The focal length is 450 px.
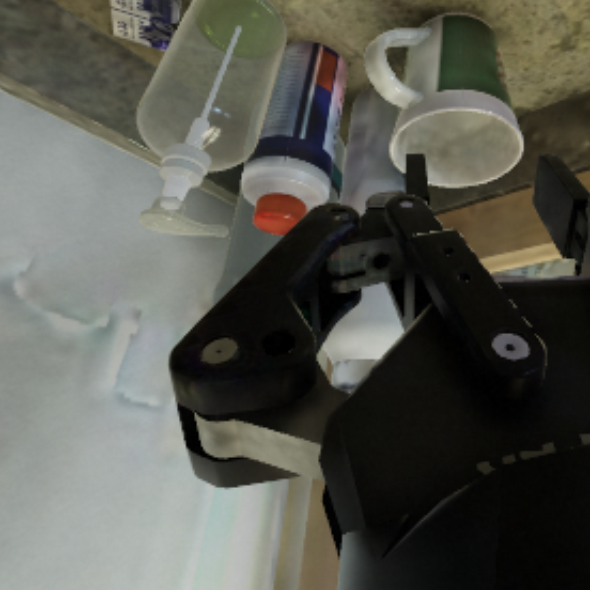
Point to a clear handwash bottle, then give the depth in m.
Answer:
(221, 82), 0.271 m

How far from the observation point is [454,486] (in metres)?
0.066

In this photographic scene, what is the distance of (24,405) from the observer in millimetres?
370

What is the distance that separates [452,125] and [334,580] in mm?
348

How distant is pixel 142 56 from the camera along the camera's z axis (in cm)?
39.6

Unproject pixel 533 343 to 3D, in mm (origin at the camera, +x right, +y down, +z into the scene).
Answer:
(40, 7, 72)

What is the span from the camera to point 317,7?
0.300m

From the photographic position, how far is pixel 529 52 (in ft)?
0.953

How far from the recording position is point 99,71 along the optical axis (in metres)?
0.375

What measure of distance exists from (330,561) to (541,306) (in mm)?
381

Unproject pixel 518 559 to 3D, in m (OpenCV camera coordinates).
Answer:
(0.019, 0.019, 0.041)

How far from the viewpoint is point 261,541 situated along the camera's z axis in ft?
1.559

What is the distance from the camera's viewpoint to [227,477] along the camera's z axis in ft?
0.325

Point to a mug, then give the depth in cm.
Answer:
(458,144), 31.7 cm
